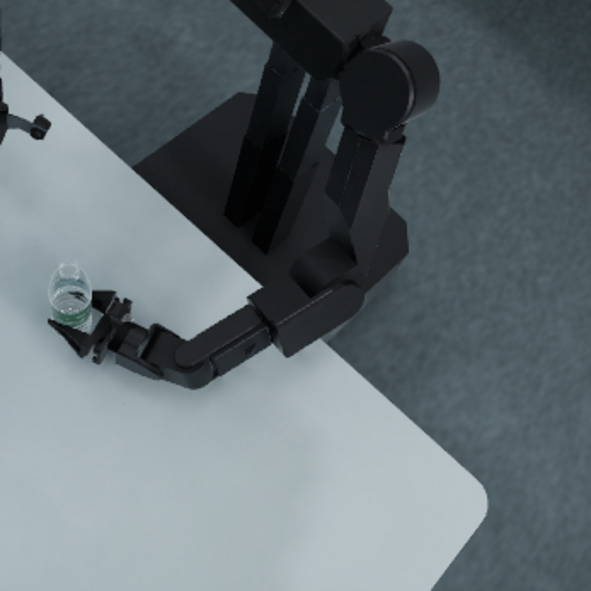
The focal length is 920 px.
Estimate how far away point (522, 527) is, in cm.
236.0
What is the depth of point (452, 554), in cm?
154.8
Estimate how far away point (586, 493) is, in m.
2.451
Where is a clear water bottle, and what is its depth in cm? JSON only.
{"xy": [70, 310], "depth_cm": 139.8}
